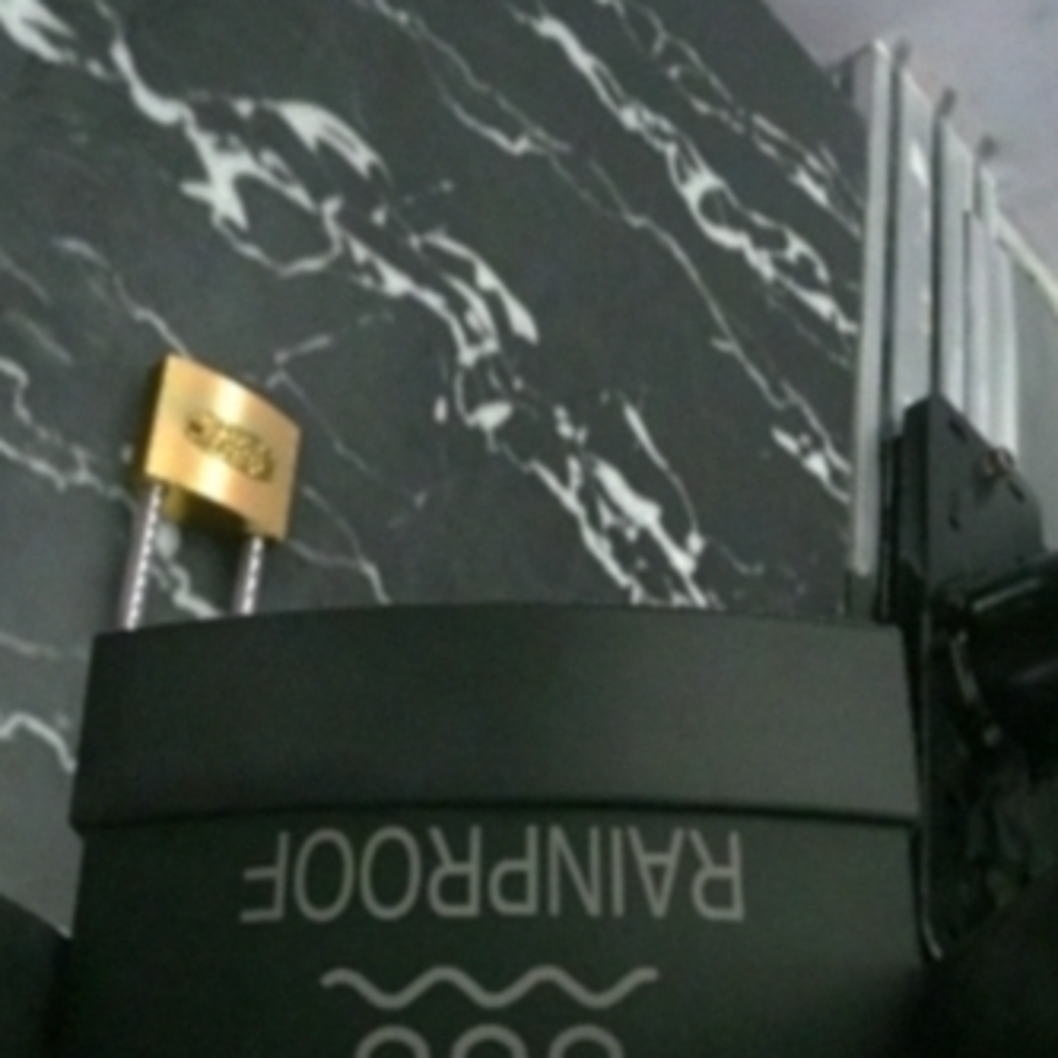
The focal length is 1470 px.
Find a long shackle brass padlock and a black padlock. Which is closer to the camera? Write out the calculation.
Long shackle brass padlock: pixel (211, 446), depth ≈ 25.8 cm
Black padlock: pixel (278, 1002), depth ≈ 9.0 cm
Depths: 9.0 < 25.8
Closer to the camera: black padlock
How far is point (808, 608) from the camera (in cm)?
41.1
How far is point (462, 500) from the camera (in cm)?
32.0
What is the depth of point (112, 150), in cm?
27.8
